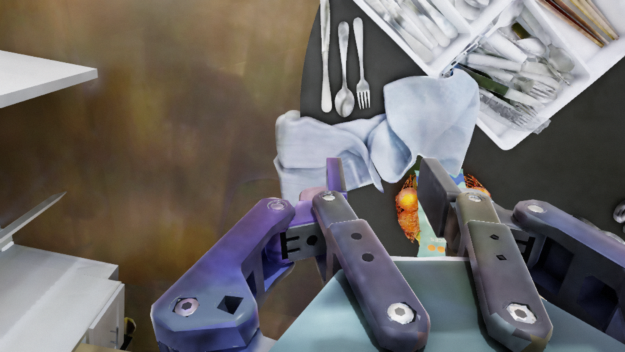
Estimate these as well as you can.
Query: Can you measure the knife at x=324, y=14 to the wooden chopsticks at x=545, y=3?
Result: roughly 38.6 cm
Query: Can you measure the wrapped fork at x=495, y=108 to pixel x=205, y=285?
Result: roughly 69.8 cm
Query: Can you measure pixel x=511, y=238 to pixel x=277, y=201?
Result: roughly 7.3 cm
